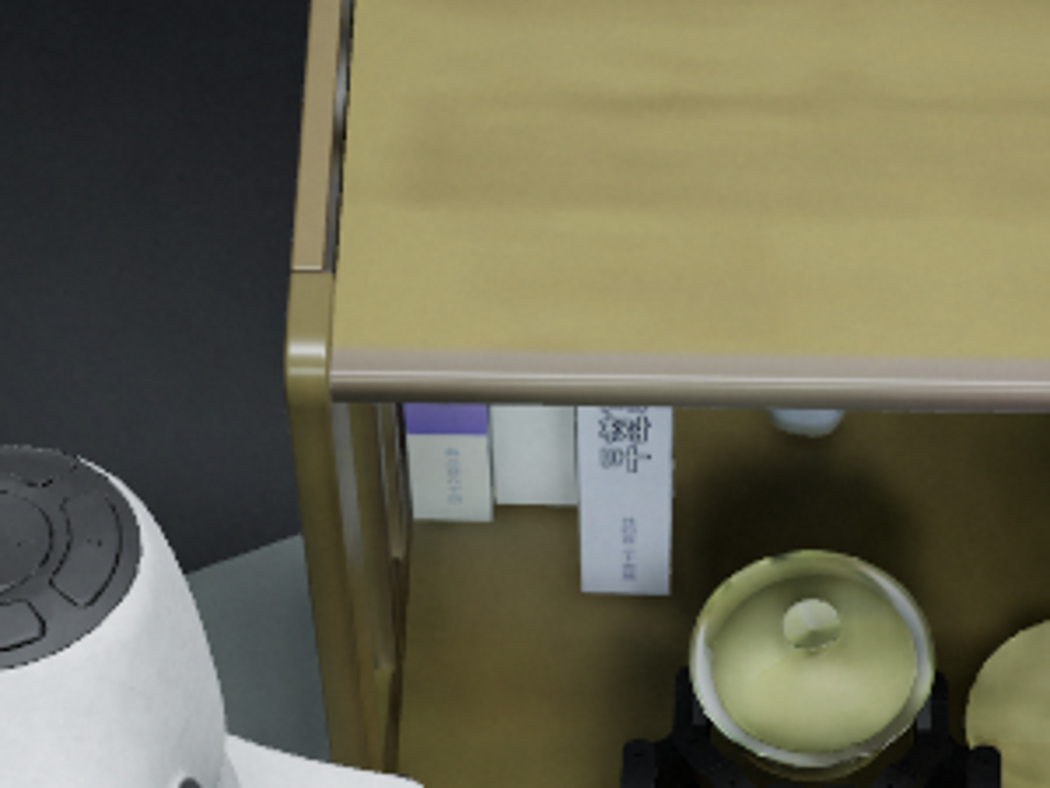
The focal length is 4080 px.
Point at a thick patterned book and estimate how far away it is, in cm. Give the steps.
Position in the image: (607, 474)
Endpoints: (577, 500), (672, 500)
Span in pixels = 672 - 577 = 95 px
Real span ≈ 3.6 cm
Distance = focal length · real span / span in pixels = 4080 · 3.6 / 95 = 154.6 cm
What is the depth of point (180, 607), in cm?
90.2
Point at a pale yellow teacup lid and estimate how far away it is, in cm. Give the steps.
Position in the image: (799, 681)
Endpoints: (710, 663), (917, 663)
Span in pixels = 917 - 710 = 207 px
Real span ≈ 7.5 cm
Distance = focal length · real span / span in pixels = 4080 · 7.5 / 207 = 147.8 cm
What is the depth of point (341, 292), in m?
1.225
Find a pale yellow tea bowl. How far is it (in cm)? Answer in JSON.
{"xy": [782, 565], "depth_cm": 150.6}
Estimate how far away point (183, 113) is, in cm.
229.8
